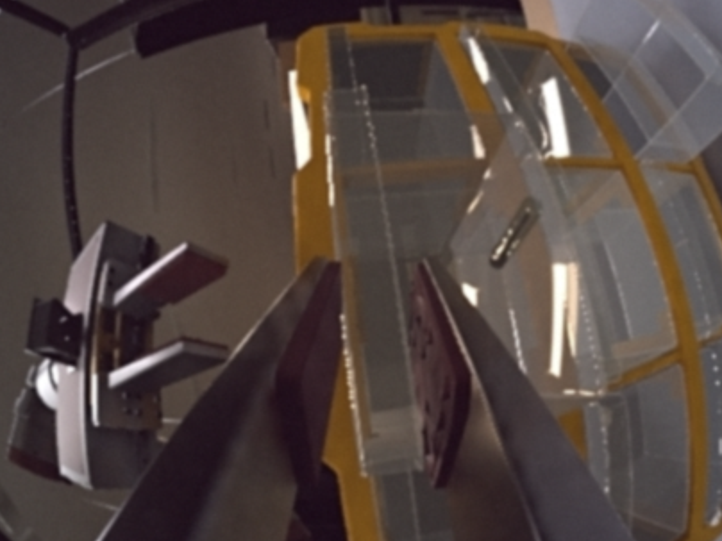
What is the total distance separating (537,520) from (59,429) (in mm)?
252

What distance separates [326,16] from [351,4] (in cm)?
52.8

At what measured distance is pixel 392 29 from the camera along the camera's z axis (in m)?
0.192

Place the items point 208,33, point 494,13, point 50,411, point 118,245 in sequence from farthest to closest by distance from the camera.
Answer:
point 494,13 > point 208,33 > point 50,411 > point 118,245

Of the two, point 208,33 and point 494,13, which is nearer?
point 208,33

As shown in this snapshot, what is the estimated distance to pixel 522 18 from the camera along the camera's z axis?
42.64 inches

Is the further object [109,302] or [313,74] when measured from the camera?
[313,74]

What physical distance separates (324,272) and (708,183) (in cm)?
29.4

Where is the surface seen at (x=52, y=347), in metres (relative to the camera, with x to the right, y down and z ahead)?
(-0.138, 0.035, 0.101)

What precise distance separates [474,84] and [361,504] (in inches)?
8.76

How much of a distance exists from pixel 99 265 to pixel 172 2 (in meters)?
1.242

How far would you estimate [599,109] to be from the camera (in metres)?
0.166

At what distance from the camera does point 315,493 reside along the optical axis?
1142mm

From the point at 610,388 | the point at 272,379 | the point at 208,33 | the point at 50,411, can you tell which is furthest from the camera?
the point at 208,33

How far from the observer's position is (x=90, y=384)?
12.1 centimetres

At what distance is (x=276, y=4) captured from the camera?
94.1 cm

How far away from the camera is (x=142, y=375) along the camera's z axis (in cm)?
11.1

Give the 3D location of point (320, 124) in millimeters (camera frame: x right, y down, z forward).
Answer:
(-22, -76, 162)

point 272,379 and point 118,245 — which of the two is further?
point 118,245

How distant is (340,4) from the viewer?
0.989 metres

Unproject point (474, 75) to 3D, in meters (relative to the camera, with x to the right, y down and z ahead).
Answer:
(0.069, -0.121, 0.174)

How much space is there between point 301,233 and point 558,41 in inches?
10.17

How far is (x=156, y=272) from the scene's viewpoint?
121mm
